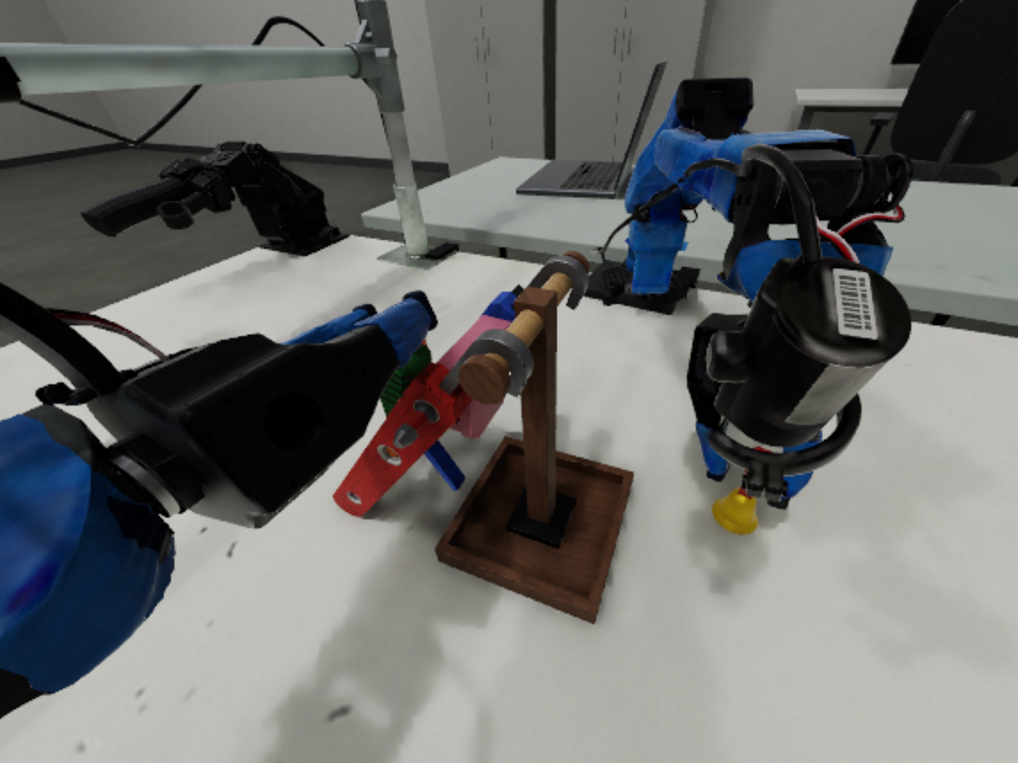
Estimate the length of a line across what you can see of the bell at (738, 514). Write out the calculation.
Actual size: about 2.8 cm
Edges: (728, 494), (747, 533)
Size in the image = sqrt((747 - 728)^2 + (533 - 494)^2) = 43 px
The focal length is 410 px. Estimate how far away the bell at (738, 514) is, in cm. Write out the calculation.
Depth = focal length * actual size / size in the image = 410 * 2.8 / 43 = 26.7 cm
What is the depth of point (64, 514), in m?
0.080
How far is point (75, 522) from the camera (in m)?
0.080
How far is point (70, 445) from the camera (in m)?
0.096
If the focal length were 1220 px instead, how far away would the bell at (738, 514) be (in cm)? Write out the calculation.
Depth = focal length * actual size / size in the image = 1220 * 2.8 / 43 = 79.4 cm
